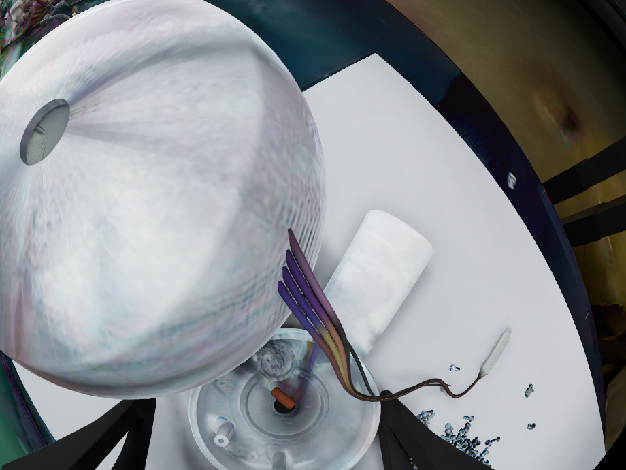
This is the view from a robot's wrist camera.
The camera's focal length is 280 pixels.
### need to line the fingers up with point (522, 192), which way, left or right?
right

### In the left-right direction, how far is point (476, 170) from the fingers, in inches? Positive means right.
5.2

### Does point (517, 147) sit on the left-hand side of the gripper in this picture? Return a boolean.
False

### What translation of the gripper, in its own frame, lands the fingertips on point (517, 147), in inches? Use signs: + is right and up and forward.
(7.3, 4.1, 3.7)

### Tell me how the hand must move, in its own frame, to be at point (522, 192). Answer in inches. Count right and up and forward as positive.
(7.0, 2.9, 3.0)

